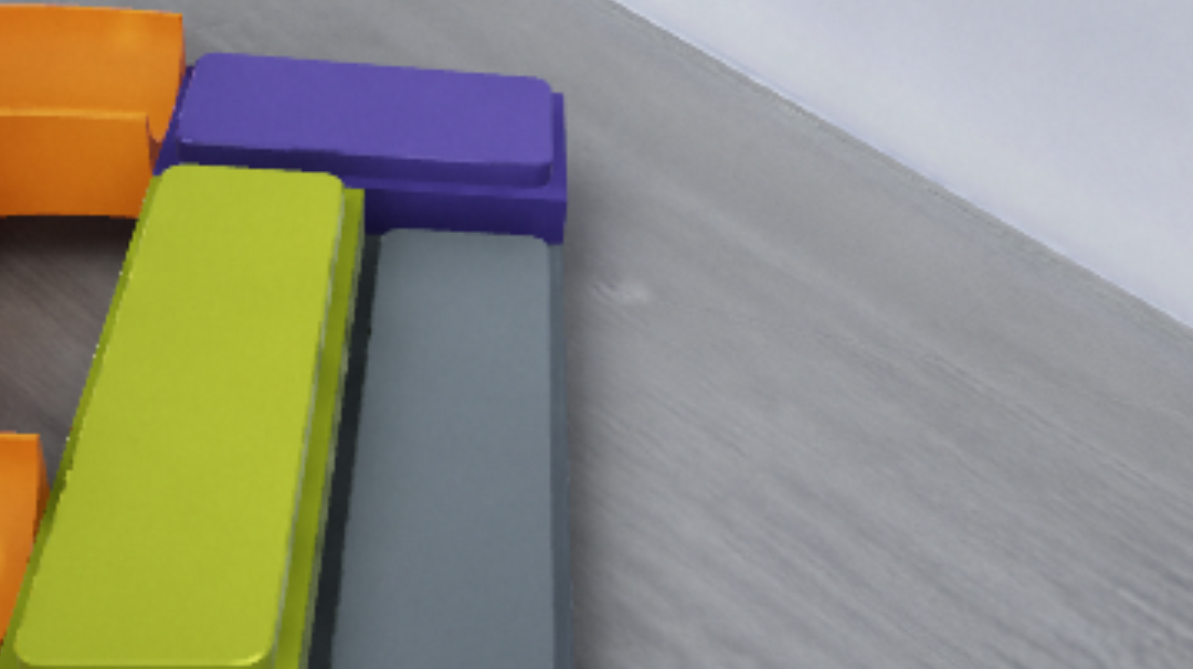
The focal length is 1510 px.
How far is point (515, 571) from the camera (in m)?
0.192
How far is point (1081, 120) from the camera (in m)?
0.318
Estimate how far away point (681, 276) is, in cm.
26.7
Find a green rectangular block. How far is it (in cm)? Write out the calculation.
Position in the image: (207, 505)
Edges: (63, 453), (331, 489)
Span in the image = √((331 − 63)² + (489 − 453)²) = 270 px
Actual span ≈ 3.3 cm
Depth = focal length × actual span / span in the image = 1510 × 3.3 / 270 = 18.5 cm
